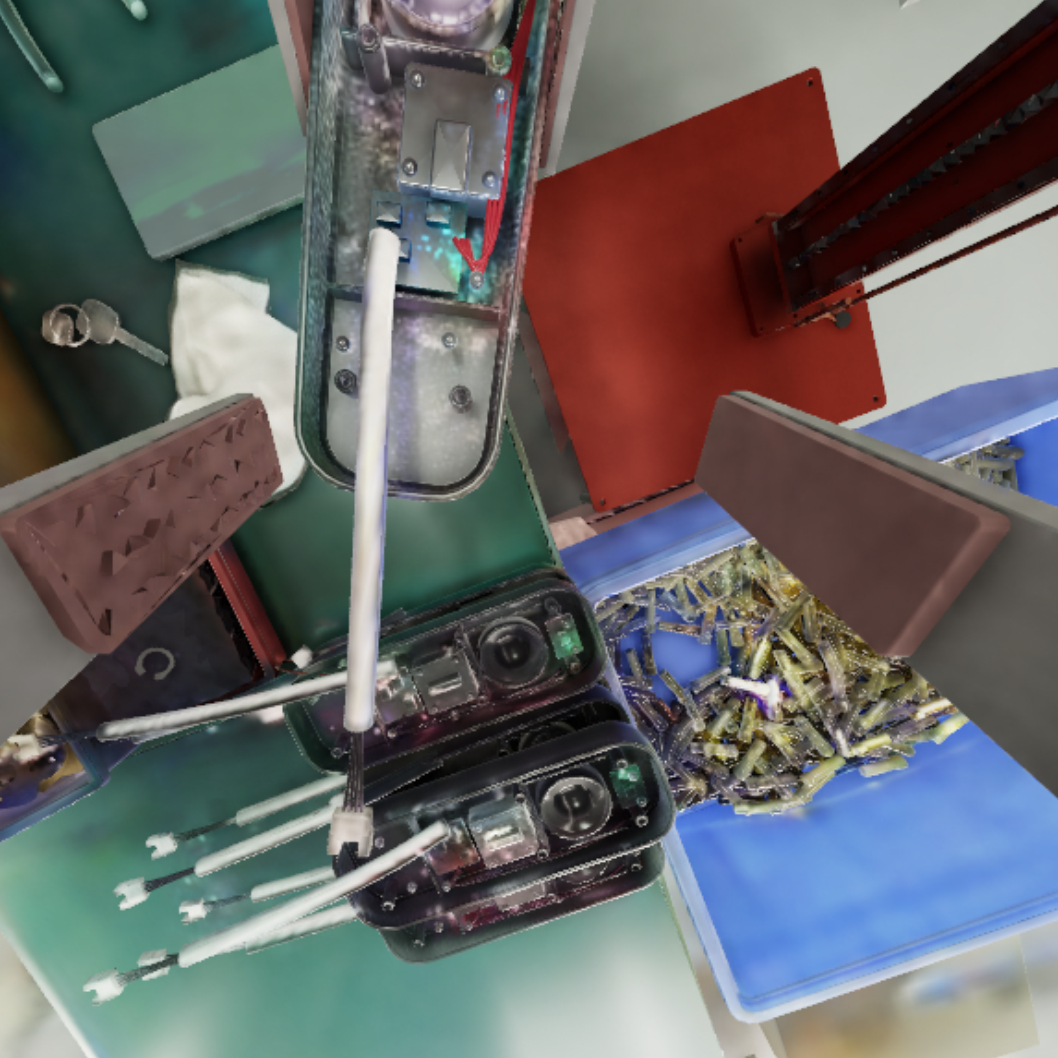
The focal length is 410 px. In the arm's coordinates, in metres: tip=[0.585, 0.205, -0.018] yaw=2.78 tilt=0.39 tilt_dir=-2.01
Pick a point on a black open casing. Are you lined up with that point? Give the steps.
Black open casing: pixel (468, 831)
Spot straight below the gripper: (482, 455)
Error right in the image ≈ -0.007 m
Error up in the image ≈ -0.229 m
Image right, in the arm's axes = (cos(yaw), sin(yaw)) = (cos(2.78), sin(2.78)) = (-0.935, 0.354)
Image up, in the arm's axes = (-sin(yaw), cos(yaw)) = (-0.354, -0.935)
Move = error right × image right + error up × image up = -0.007 × (-0.935, 0.354) + (-0.229) × (-0.354, -0.935) = (0.088, 0.212) m
Goal = tip + move = (0.585, 0.205) + (0.088, 0.212) = (0.673, 0.417) m
Distance to move = √(0.088² + 0.212²) = 0.230 m
Lined up (within 0.02 m)? 0.230 ≥ 0.02, so no
